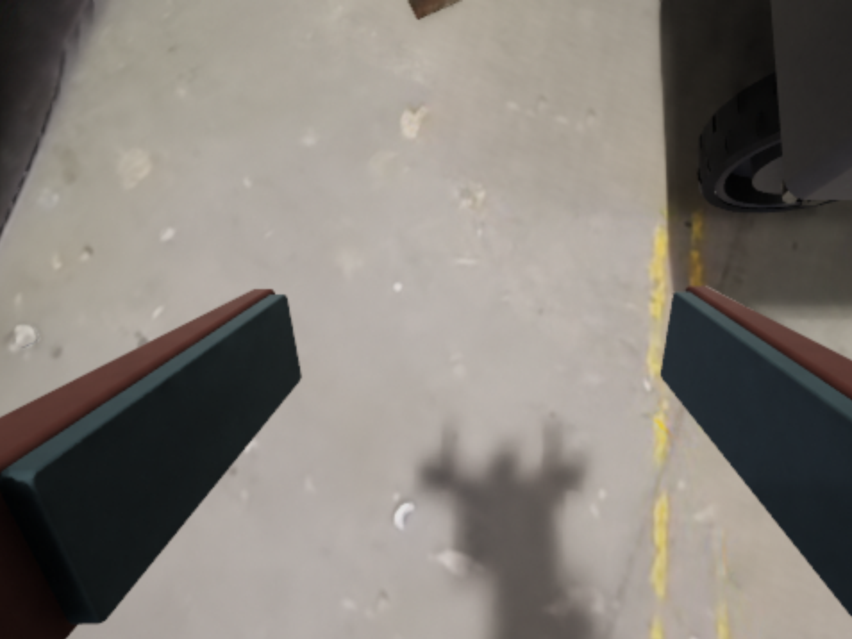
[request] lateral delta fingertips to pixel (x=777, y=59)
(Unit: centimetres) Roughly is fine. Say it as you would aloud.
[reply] right seventeen centimetres
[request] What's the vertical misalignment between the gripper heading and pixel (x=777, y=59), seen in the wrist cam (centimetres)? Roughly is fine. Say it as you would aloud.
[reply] up eight centimetres
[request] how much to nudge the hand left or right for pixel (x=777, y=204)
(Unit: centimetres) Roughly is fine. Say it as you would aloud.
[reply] right twenty-seven centimetres
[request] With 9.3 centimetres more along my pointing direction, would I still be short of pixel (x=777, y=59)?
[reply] yes
